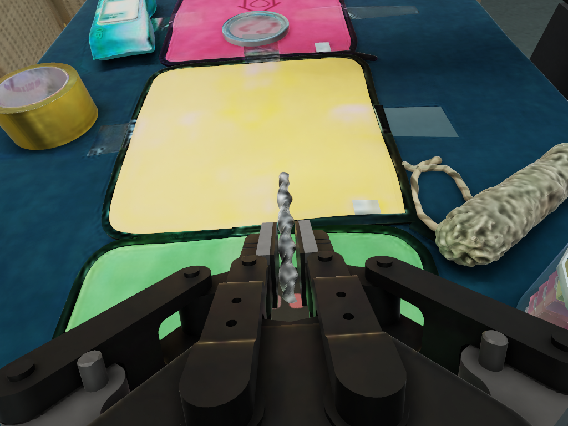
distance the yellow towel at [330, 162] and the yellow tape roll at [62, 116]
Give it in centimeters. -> 29.8 centimeters.
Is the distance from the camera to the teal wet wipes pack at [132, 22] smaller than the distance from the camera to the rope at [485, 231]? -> No.
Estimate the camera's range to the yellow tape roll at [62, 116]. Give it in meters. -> 0.382 meters.
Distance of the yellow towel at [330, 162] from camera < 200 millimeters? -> No.
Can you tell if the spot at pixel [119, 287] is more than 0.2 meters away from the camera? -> Yes.
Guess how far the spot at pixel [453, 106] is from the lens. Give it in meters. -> 0.407 meters.
